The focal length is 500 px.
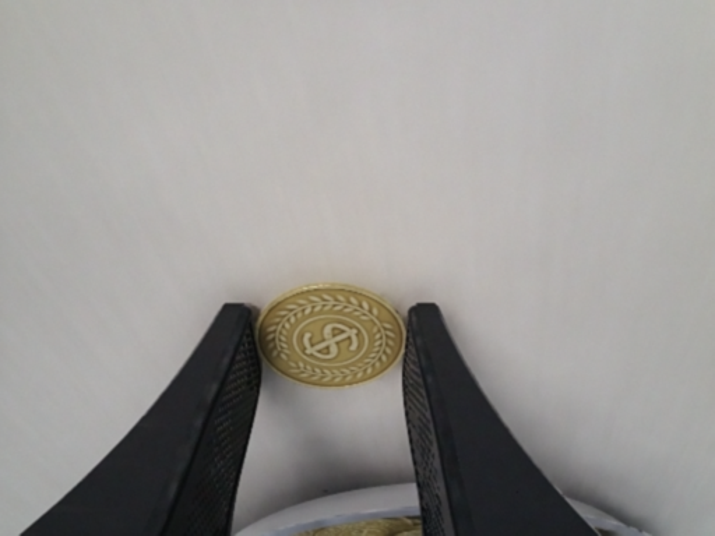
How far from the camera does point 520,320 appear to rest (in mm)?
117

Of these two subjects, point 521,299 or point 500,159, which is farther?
point 521,299

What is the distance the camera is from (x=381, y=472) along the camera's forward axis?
0.526 feet

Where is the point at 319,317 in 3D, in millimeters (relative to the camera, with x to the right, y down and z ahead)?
(-8, 11, 109)

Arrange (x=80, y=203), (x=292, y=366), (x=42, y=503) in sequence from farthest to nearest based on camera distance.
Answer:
1. (x=42, y=503)
2. (x=292, y=366)
3. (x=80, y=203)

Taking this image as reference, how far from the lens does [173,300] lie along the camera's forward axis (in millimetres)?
111

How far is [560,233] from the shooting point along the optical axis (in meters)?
0.101

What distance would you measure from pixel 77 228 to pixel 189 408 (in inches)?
1.73

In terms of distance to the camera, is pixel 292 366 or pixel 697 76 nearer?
pixel 697 76

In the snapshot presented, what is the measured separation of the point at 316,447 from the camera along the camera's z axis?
150mm

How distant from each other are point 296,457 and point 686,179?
124 millimetres

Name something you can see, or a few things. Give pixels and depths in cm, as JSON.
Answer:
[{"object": "gold coin", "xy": [328, 355], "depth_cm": 11.6}]

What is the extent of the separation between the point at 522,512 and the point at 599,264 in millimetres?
60

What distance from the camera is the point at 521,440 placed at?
15.0 centimetres

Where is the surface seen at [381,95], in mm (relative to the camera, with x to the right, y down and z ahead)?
(4, -28, 82)

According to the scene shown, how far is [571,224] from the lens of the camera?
10.0 cm

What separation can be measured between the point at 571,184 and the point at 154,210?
0.079 m

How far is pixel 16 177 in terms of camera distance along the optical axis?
91 millimetres
